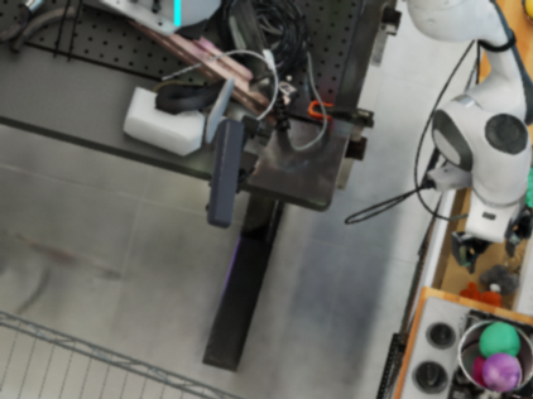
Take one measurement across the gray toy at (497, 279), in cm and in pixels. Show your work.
Real size ~ 6.1 cm
Edge pixels: (488, 270), (512, 294)
Apparent size = sqrt((512 - 488)**2 + (294 - 270)**2) = 34 px
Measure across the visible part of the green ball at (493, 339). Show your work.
Real size ~ 6.4 cm
Edge pixels: (479, 341), (518, 338)
Apparent size = sqrt((518 - 479)**2 + (341 - 338)**2) = 39 px
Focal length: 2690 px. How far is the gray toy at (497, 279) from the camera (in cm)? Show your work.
Depth = focal length * real size / apparent size = 2690 * 6.1 / 34 = 482.6 cm
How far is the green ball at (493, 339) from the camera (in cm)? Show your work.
Depth = focal length * real size / apparent size = 2690 * 6.4 / 39 = 441.4 cm
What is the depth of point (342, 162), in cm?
459.5
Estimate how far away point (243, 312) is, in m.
5.048
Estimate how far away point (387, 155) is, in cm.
529.7
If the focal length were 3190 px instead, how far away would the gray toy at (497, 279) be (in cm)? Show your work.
Depth = focal length * real size / apparent size = 3190 * 6.1 / 34 = 572.3 cm
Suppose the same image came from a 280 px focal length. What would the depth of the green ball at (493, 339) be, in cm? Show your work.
Depth = focal length * real size / apparent size = 280 * 6.4 / 39 = 45.9 cm
